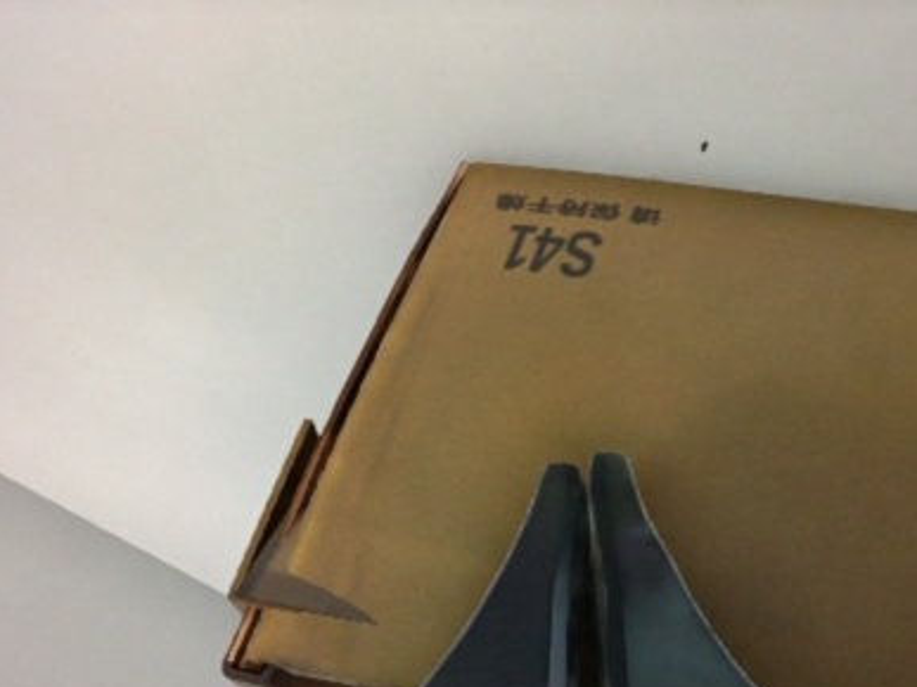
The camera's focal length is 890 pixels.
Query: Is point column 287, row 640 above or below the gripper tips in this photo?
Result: Below.
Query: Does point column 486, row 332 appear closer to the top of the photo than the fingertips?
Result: Yes.
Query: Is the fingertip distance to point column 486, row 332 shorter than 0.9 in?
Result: No.
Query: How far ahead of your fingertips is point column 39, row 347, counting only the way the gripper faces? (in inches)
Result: Around 7.5 in.
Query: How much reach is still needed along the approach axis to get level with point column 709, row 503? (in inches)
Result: Around 0.3 in.
